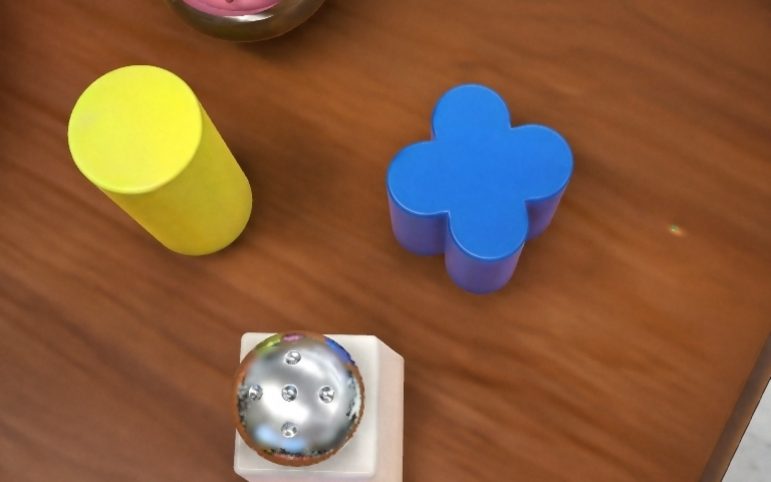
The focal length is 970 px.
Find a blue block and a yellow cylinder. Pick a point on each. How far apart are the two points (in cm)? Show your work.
Blue block: pixel (444, 191), depth ≈ 22.5 cm
Yellow cylinder: pixel (167, 189), depth ≈ 21.2 cm
Gap across the image ≈ 6.1 cm
Depth gap = 22.5 − 21.2 = 1.3 cm
Distance = √(gap across the image² + depth gap²) = √(6.1² + 1.3²) = 6.2 cm
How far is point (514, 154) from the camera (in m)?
0.226
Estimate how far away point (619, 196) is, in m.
0.263
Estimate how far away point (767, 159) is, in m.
0.264
